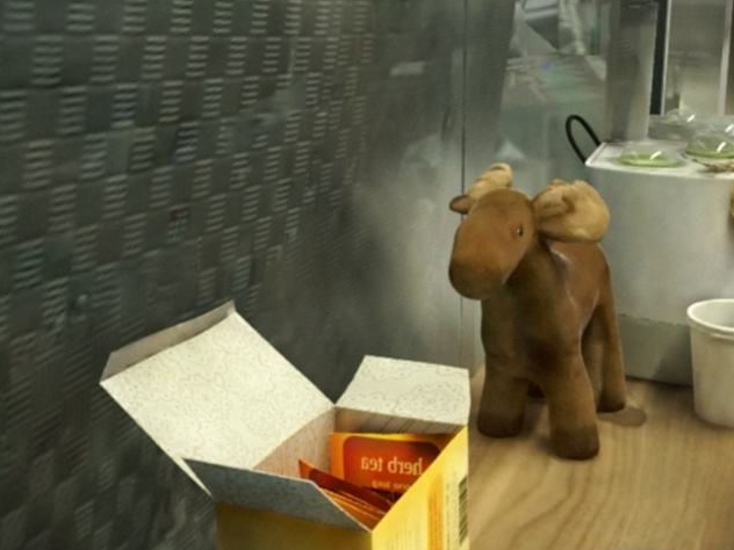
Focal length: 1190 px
Q: The yellow open box located at <221, 419> vs the white cup located at <733, 398>: is the first one farther from the camera? True or false?
A: false
Q: How far away does the brown plush moose located at <576, 346> sit from the point where this was shot in cm?
A: 68
Q: In this picture, how far from the camera is the point at <440, 505> in cm?
A: 51
Q: Can you tell me whether the point at <301, 509> or the point at <483, 302> is closer to the camera?
A: point at <301, 509>
Q: The point at <325, 499> further away than the point at <605, 221>? True or false?
A: false
Q: What's the depth of the point at <505, 490> in this frame in cm?
A: 65
